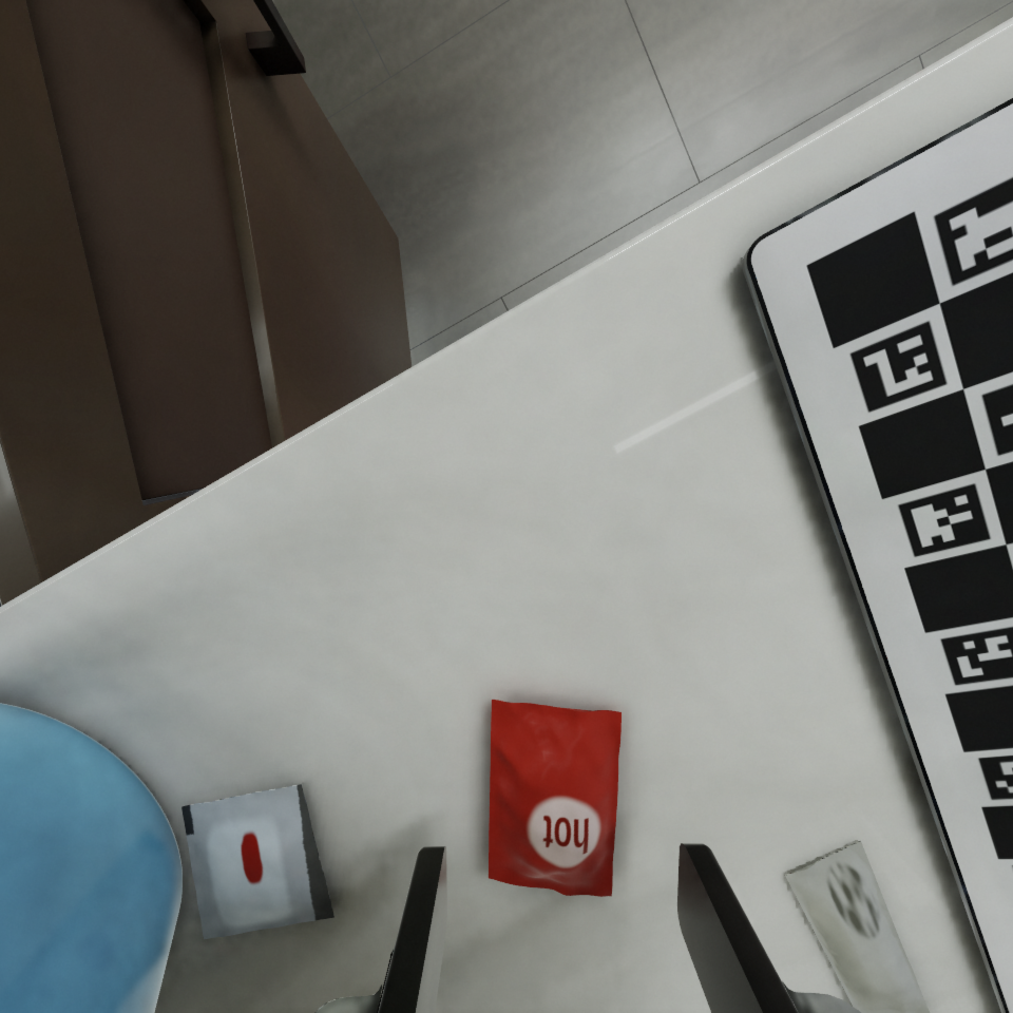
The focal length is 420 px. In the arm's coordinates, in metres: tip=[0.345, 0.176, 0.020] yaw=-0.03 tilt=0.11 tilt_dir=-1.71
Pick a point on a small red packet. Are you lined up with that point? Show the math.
Small red packet: pixel (530, 784)
Spot straight below the gripper: (554, 808)
Error right in the image ≈ -0.006 m
Error up in the image ≈ 0.007 m
Image right, in the arm's axes = (cos(yaw), sin(yaw)) = (cos(-0.03), sin(-0.03)) = (1.000, -0.030)
Image up, in the arm's axes = (-sin(yaw), cos(yaw)) = (0.030, 1.000)
Move = error right × image right + error up × image up = -0.006 × (1.000, -0.030) + 0.007 × (0.030, 1.000) = (-0.006, 0.007) m
New position = tip + move = (0.345, 0.176) + (-0.006, 0.007) = (0.339, 0.183) m
Distance to move = √((-0.006)² + 0.007²) = 0.009 m
Lined up (within 0.02 m)? 0.009 < 0.02, so yes
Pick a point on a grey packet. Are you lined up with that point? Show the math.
Grey packet: pixel (273, 883)
Spot straight below the gripper: (554, 808)
Error right in the image ≈ -0.087 m
Error up in the image ≈ -0.036 m
Image right, in the arm's axes = (cos(yaw), sin(yaw)) = (cos(-0.03), sin(-0.03)) = (1.000, -0.030)
Image up, in the arm's axes = (-sin(yaw), cos(yaw)) = (0.030, 1.000)
Move = error right × image right + error up × image up = -0.087 × (1.000, -0.030) + (-0.036) × (0.030, 1.000) = (-0.088, -0.033) m
New position = tip + move = (0.345, 0.176) + (-0.088, -0.033) = (0.257, 0.143) m
Distance to move = √((-0.088)² + (-0.033)²) = 0.094 m
Lined up (within 0.02 m)? 0.094 ≥ 0.02, so no
